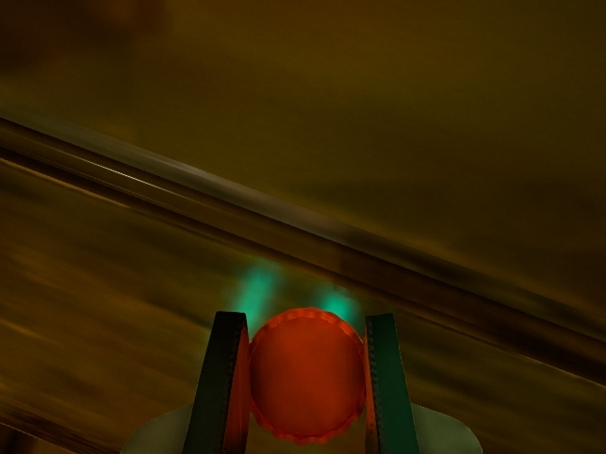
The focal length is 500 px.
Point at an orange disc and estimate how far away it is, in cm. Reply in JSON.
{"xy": [296, 361], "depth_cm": 12.4}
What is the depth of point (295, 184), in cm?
15.9
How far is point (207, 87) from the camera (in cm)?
16.2
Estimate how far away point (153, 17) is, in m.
0.164
